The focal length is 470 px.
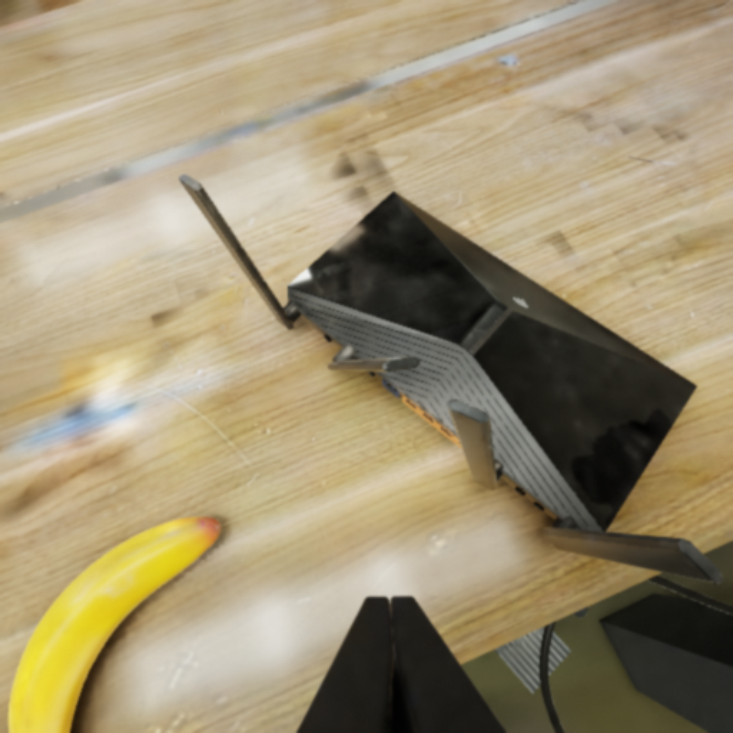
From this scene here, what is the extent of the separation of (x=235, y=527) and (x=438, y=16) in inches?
20.69

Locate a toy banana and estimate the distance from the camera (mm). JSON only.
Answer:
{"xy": [103, 599], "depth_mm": 271}

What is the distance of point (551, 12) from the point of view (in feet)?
1.577

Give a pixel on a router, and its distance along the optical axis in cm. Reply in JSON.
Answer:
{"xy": [530, 354], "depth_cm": 31.3}

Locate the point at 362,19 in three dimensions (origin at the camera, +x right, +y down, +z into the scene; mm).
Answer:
(-4, -362, 494)

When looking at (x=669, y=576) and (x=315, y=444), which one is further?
(x=669, y=576)

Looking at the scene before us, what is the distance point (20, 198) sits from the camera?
0.433 metres

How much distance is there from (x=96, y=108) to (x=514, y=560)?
0.551 m

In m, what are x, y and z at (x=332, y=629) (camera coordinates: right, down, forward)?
(-0.021, 0.162, 0.292)

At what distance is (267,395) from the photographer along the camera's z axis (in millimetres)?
350

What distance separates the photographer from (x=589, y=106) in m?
0.432

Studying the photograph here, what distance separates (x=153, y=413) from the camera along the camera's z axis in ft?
1.148

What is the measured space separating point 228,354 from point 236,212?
0.134 metres

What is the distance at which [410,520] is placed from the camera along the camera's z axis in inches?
12.30

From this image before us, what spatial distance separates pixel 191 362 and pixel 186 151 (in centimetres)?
21.6

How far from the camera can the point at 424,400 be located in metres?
0.310

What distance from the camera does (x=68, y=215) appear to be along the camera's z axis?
42.2 centimetres

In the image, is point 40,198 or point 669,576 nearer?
point 40,198

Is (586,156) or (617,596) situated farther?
(617,596)
